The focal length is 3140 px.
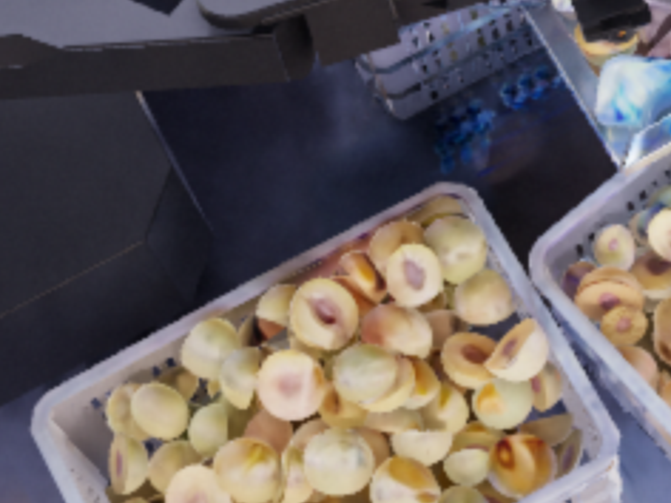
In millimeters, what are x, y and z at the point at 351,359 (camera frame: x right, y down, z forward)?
(16, 108, 3141)

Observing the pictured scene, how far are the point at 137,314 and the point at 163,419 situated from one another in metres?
0.266

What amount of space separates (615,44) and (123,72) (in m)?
0.484

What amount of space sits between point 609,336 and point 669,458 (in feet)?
0.794

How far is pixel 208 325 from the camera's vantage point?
3.224 m

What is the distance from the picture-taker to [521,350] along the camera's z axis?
10.240 feet

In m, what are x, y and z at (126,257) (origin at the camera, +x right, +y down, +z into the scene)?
(-0.219, 0.006, 3.317)

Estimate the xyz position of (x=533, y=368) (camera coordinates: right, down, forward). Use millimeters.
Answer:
(197, 116, 3133)

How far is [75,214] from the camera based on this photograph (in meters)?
3.329

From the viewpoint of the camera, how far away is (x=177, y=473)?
3194mm

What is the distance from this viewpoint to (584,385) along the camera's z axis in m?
3.142

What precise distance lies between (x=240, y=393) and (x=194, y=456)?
0.302 ft

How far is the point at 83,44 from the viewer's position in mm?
2859

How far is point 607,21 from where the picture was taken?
2955 mm

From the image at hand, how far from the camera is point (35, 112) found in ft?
11.087

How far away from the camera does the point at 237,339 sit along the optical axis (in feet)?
10.618
